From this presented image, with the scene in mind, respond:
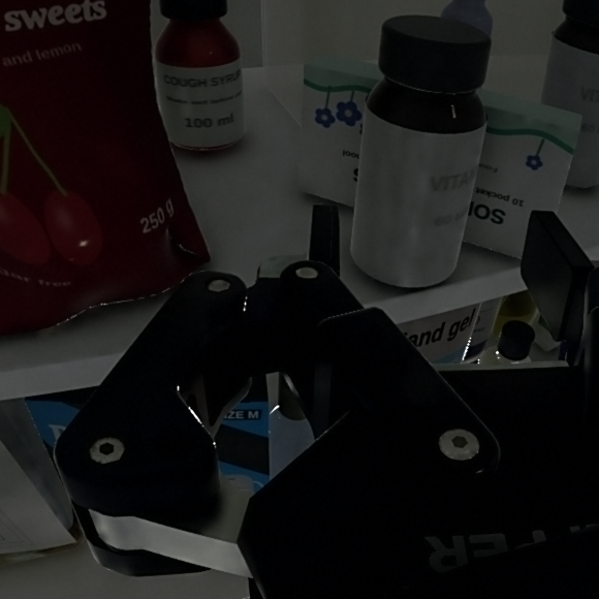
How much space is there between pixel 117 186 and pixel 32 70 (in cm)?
5.7

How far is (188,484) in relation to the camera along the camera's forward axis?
80mm

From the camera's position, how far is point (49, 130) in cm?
19.3

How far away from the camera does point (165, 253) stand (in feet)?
0.716

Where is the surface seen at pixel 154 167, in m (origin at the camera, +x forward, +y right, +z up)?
(0.219, -0.056, 0.049)

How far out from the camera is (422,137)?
187mm

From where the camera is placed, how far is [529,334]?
422 mm

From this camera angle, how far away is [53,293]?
196 mm

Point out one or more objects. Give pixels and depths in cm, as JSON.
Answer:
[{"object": "red bag", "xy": [42, 21], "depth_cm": 20.4}]

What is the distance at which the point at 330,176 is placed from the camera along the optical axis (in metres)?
0.271

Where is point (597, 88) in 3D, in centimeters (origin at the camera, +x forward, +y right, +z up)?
(26.0, 15.1, 10.2)

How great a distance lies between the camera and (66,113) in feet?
0.651

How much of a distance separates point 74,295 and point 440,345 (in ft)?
0.841

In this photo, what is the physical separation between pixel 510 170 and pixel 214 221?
0.434 ft
